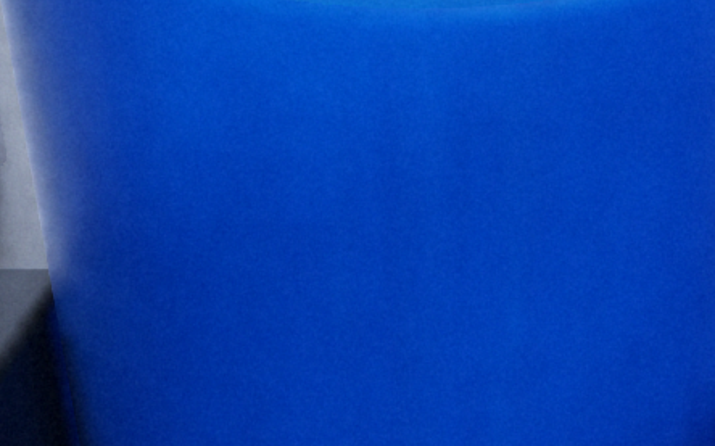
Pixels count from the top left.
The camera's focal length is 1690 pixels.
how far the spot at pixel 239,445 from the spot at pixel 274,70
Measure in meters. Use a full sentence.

Measured point to point, the spot at pixel 239,445 and the spot at pixel 274,70 are 0.018 meters apart.

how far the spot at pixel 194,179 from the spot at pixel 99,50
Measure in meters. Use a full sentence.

Measured point to point, the spot at pixel 194,179 and the spot at pixel 99,50 are 0.005 meters apart.

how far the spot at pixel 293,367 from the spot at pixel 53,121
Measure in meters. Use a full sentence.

Measured point to point, the spot at pixel 293,367 and the spot at pixel 53,121 are 0.012 meters apart.

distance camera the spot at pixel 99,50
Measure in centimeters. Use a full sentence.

Looking through the camera, the spot at pixel 99,50 is about 5.6 centimeters away.

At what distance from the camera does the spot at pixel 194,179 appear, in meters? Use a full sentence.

The depth of the spot at pixel 194,179 is 0.057 meters.

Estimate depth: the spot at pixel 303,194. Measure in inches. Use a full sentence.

The range from the camera to the spot at pixel 303,194 is 2.2 inches.

